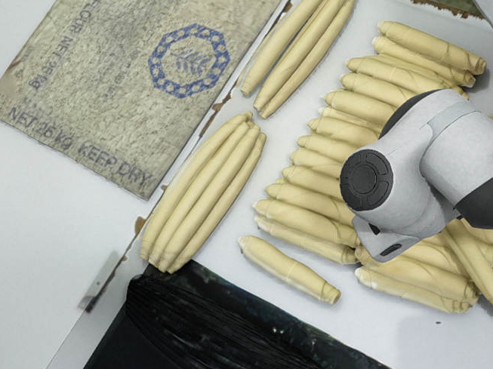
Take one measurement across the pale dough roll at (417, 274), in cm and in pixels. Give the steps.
Real span ≈ 19.1 cm
Opposite edges: (354, 251), (479, 296)
Span in the image = √((479 − 354)² + (296 − 251)²) = 133 px
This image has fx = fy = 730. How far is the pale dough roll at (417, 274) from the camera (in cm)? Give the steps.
Depth = focal length × real span / span in the image = 730 × 19.1 / 133 = 104.8 cm
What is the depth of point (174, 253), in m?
1.24
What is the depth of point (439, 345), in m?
1.10
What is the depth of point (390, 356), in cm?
111.4
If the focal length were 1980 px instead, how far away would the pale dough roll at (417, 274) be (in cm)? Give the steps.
Depth = focal length × real span / span in the image = 1980 × 19.1 / 133 = 284.3 cm
